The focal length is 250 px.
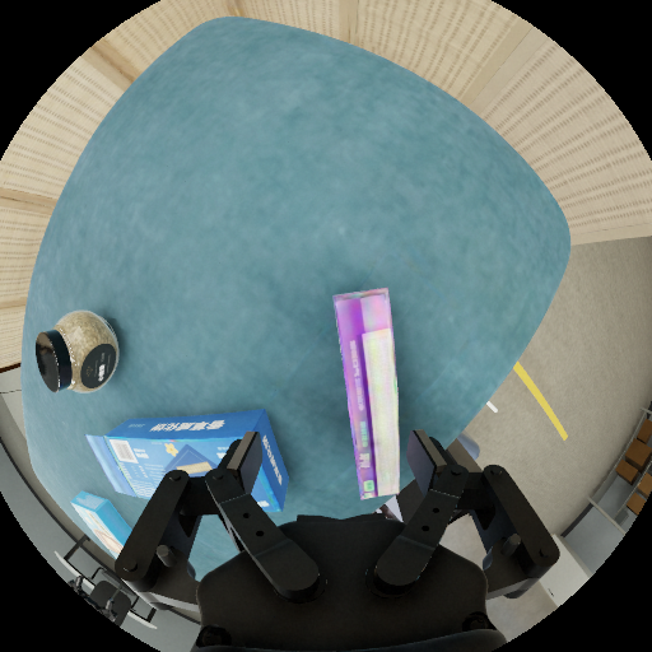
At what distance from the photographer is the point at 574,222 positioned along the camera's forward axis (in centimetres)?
41.6

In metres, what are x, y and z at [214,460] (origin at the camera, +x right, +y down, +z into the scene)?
(-0.104, 0.125, 0.195)

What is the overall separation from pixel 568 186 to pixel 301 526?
815mm

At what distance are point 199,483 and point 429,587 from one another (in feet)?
0.312

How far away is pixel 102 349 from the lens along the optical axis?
0.660ft

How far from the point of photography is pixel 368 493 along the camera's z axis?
194 mm

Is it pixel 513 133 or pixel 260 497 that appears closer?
pixel 260 497

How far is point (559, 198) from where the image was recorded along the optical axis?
1.349 feet

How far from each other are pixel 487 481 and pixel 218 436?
0.672 ft

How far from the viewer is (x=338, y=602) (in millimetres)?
36

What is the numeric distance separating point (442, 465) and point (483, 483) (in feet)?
0.070

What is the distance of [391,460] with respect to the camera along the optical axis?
0.619 feet

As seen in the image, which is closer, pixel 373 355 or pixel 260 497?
pixel 373 355

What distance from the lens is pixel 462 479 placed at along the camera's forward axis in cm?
8.0

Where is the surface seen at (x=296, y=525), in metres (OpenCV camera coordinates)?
(-0.010, 0.066, 0.065)

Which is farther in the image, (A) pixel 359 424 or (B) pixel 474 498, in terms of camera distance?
(A) pixel 359 424

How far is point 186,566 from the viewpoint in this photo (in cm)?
4.4

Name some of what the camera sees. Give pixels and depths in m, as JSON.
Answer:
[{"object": "purple box", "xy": [373, 363], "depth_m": 0.177}, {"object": "glass jar", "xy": [94, 347], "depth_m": 0.188}]
